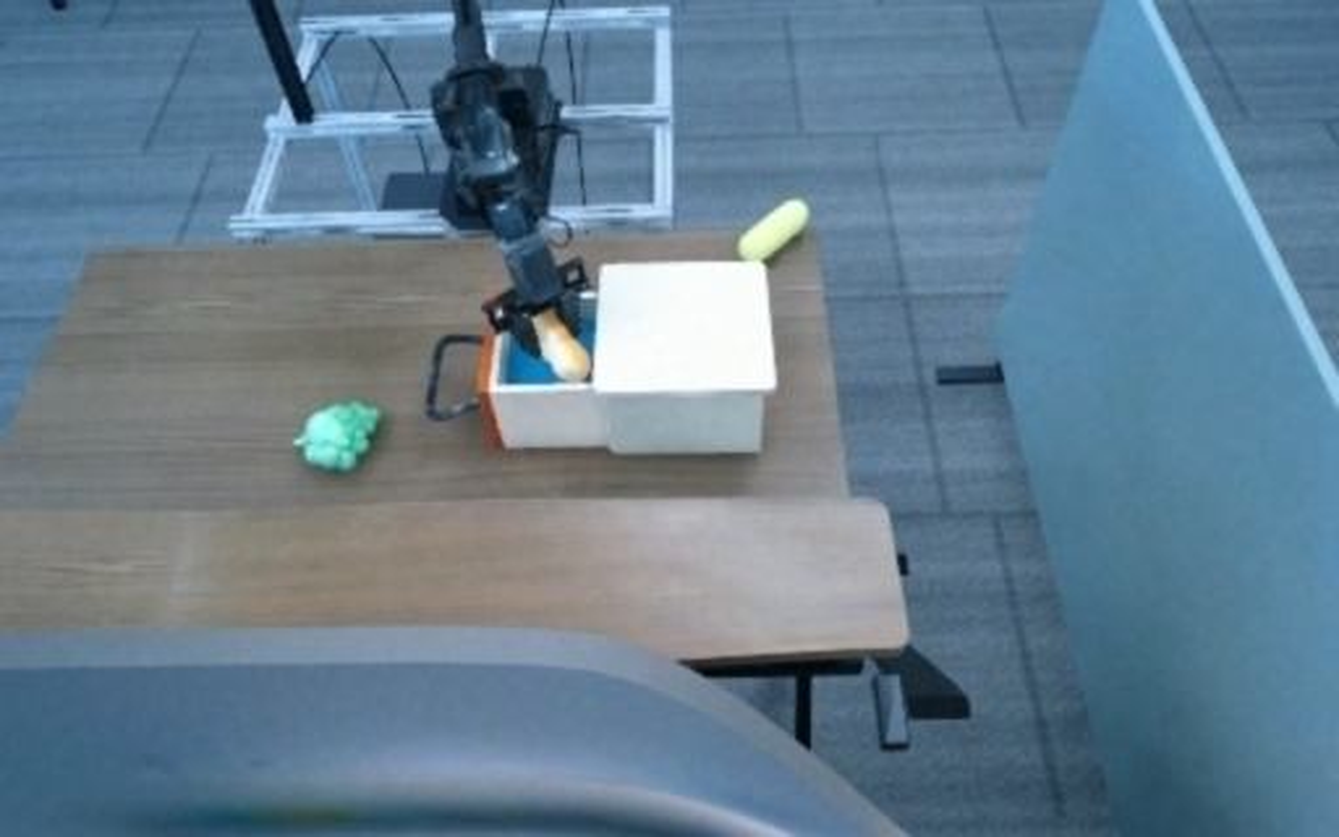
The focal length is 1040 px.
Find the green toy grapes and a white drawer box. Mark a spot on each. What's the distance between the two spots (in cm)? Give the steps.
Green toy grapes: pixel (336, 440), depth ≈ 94.7 cm
White drawer box: pixel (712, 354), depth ≈ 89.5 cm
Offset in the image plane ≈ 34.9 cm
Depth offset = 94.7 - 89.5 = 5.2 cm
Total distance = √(offset in the image plane² + depth offset²) = √(34.9² + 5.2²) = 35.3 cm
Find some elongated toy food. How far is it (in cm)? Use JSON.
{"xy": [566, 349], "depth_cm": 90.6}
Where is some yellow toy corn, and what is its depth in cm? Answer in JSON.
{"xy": [780, 226], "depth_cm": 109.4}
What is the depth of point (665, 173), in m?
1.241
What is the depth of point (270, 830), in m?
0.775
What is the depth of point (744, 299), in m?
0.932
